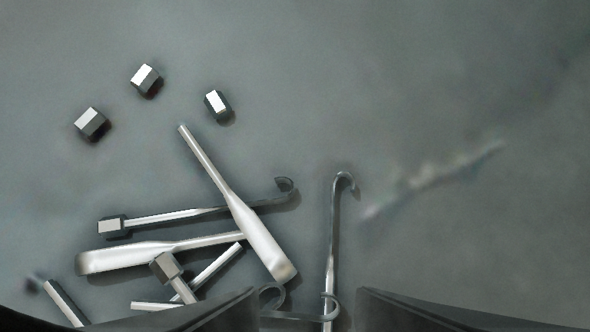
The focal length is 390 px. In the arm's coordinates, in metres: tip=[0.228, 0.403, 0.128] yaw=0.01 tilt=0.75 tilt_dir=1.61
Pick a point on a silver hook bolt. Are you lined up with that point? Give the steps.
Silver hook bolt: at (328, 287)
Spot straight below the gripper: (305, 282)
Error right in the image ≈ 0.011 m
Error up in the image ≈ -0.001 m
Image right, in the arm's axes = (cos(yaw), sin(yaw)) = (cos(0.01), sin(0.01)) = (1.000, 0.010)
Image up, in the arm's axes = (-sin(yaw), cos(yaw)) = (-0.010, 1.000)
Move = error right × image right + error up × image up = 0.011 × (1.000, 0.010) + (-0.001) × (-0.010, 1.000) = (0.011, -0.001) m
Target = tip + move = (0.228, 0.403) + (0.011, -0.001) = (0.239, 0.402) m
Length of the move = √(0.011² + (-0.001)²) = 0.011 m
Lined up (within 0.02 m)? 0.011 < 0.02, so yes
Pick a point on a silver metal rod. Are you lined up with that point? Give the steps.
Silver metal rod: at (137, 254)
Spot straight below the gripper: (305, 282)
Error right in the image ≈ -0.081 m
Error up in the image ≈ 0.014 m
Image right, in the arm's axes = (cos(yaw), sin(yaw)) = (cos(0.01), sin(0.01)) = (1.000, 0.010)
Image up, in the arm's axes = (-sin(yaw), cos(yaw)) = (-0.010, 1.000)
Move = error right × image right + error up × image up = -0.081 × (1.000, 0.010) + 0.014 × (-0.010, 1.000) = (-0.081, 0.013) m
Target = tip + move = (0.228, 0.403) + (-0.081, 0.013) = (0.147, 0.416) m
Length of the move = √((-0.081)² + 0.013²) = 0.082 m
Lined up (within 0.02 m)? 0.082 ≥ 0.02, so no
